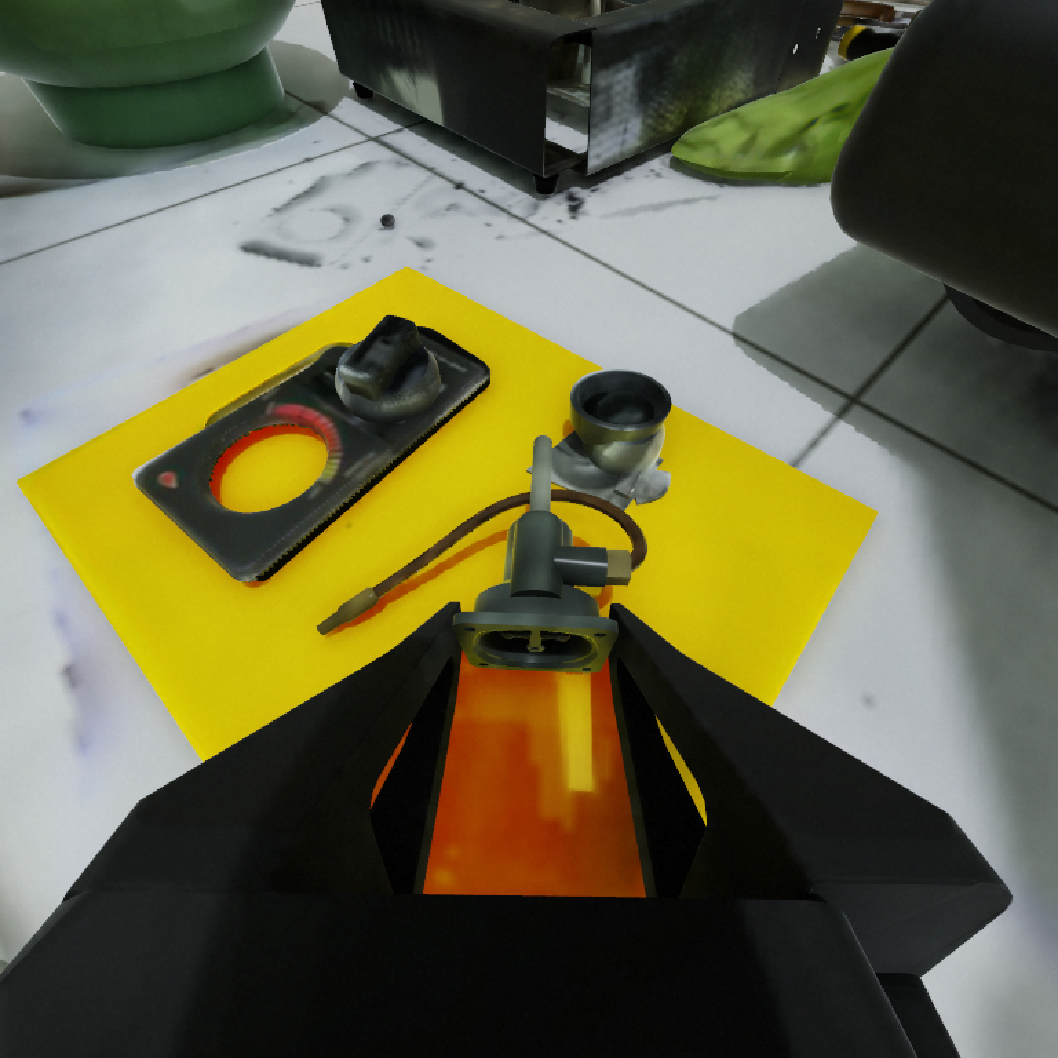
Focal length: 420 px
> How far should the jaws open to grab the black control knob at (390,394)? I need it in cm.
4.0 cm.
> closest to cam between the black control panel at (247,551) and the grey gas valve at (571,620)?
The grey gas valve.
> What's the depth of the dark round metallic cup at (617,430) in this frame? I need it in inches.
5.9 in.
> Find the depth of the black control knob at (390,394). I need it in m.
0.156 m.
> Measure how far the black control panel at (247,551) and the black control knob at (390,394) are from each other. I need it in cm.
7.4 cm.
